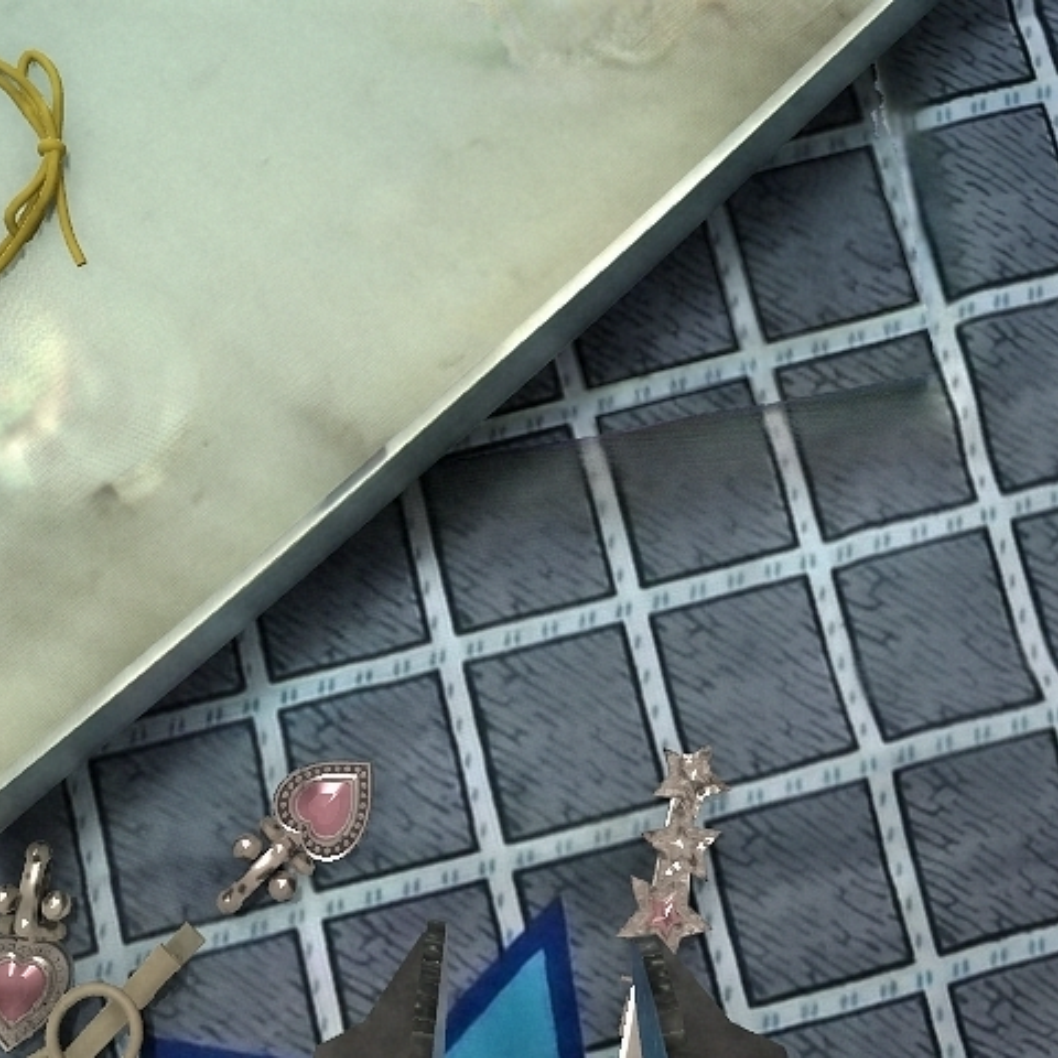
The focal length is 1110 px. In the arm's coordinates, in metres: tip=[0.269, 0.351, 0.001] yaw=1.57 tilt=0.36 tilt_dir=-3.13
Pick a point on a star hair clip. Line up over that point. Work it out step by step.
Star hair clip: at (655, 909)
Going straight down, the gripper lands at: (529, 874)
Error right in the picture ~ 0.023 m
Error up in the picture ~ -0.005 m
Picture right, in the arm's axes = (cos(yaw), sin(yaw)) = (cos(1.57), sin(1.57)) = (0.001, 1.000)
Picture up, in the arm's axes = (-sin(yaw), cos(yaw)) = (-1.000, 0.001)
Move = error right * picture right + error up * picture up = 0.023 * (0.001, 1.000) + (-0.005) * (-1.000, 0.001) = (0.005, 0.023) m
New position = tip + move = (0.269, 0.351) + (0.005, 0.023) = (0.274, 0.374) m
Distance to move = sqrt(0.005**2 + 0.023**2) = 0.024 m
Lined up already (within 0.02 m)? 0.024 >= 0.02, so no
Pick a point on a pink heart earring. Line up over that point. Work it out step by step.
Pink heart earring: at (29, 992)
Going straight down, the gripper lands at: (529, 874)
Error right in the picture ~ -0.097 m
Error up in the picture ~ -0.021 m
Picture right, in the arm's axes = (cos(yaw), sin(yaw)) = (cos(1.57), sin(1.57)) = (0.001, 1.000)
Picture up, in the arm's axes = (-sin(yaw), cos(yaw)) = (-1.000, 0.001)
Move = error right * picture right + error up * picture up = -0.097 * (0.001, 1.000) + (-0.021) * (-1.000, 0.001) = (0.021, -0.097) m
New position = tip + move = (0.269, 0.351) + (0.021, -0.097) = (0.290, 0.254) m
Distance to move = sqrt(0.021**2 + (-0.097)**2) = 0.099 m
Lined up already (within 0.02 m)? 0.099 >= 0.02, so no
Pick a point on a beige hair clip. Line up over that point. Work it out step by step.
Beige hair clip: at (159, 957)
Going straight down, the gripper lands at: (529, 874)
Error right in the picture ~ -0.071 m
Error up in the picture ~ -0.014 m
Picture right, in the arm's axes = (cos(yaw), sin(yaw)) = (cos(1.57), sin(1.57)) = (0.001, 1.000)
Picture up, in the arm's axes = (-sin(yaw), cos(yaw)) = (-1.000, 0.001)
Move = error right * picture right + error up * picture up = -0.071 * (0.001, 1.000) + (-0.014) * (-1.000, 0.001) = (0.014, -0.071) m
New position = tip + move = (0.269, 0.351) + (0.014, -0.071) = (0.283, 0.280) m
Distance to move = sqrt(0.014**2 + (-0.071)**2) = 0.072 m
Lined up already (within 0.02 m)? 0.072 >= 0.02, so no
